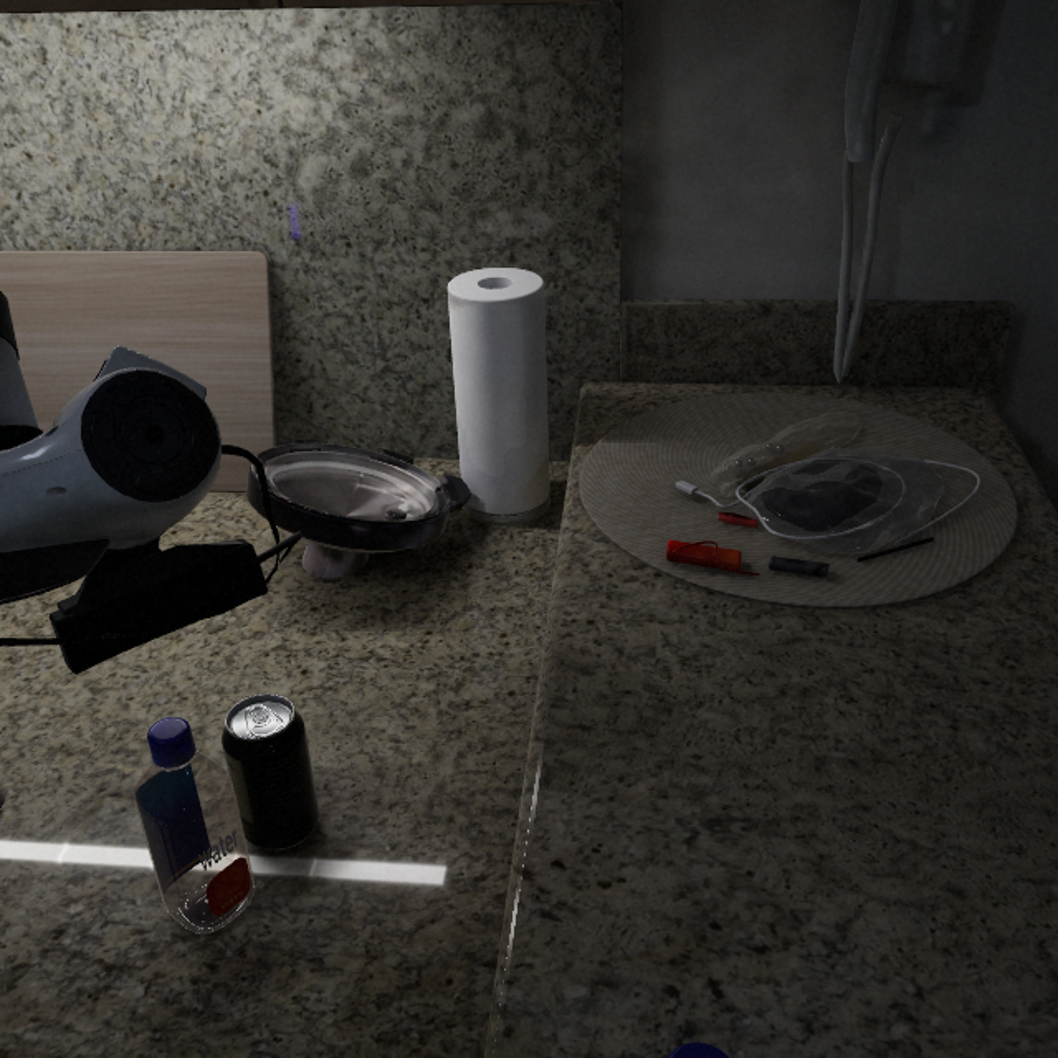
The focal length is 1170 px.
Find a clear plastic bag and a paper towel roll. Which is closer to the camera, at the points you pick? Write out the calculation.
Clear plastic bag: pixel (840, 503), depth ≈ 114.3 cm
Paper towel roll: pixel (486, 400), depth ≈ 132.3 cm
Compare the depths: 114.3 < 132.3
Closer: clear plastic bag
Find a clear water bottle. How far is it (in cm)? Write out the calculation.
Pixel: (212, 834)
Edges: (149, 853), (242, 827)
Apparent size = sqrt((242 - 149)^2 + (853 - 827)^2) = 97 px
True size ≈ 7.0 cm
Distance from the camera = focal length * true size / apparent size = 1170 * 7.0 / 97 = 84.4 cm
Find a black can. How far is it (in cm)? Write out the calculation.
Pixel: (271, 820)
Edges: (254, 696), (288, 847)
Apparent size = sqrt((288 - 254)^2 + (847 - 696)^2) = 155 px
True size ≈ 12.8 cm
Distance from the camera = focal length * true size / apparent size = 1170 * 12.8 / 155 = 96.6 cm
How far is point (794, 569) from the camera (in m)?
1.078
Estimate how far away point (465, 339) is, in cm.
129.6
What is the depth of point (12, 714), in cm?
113.4
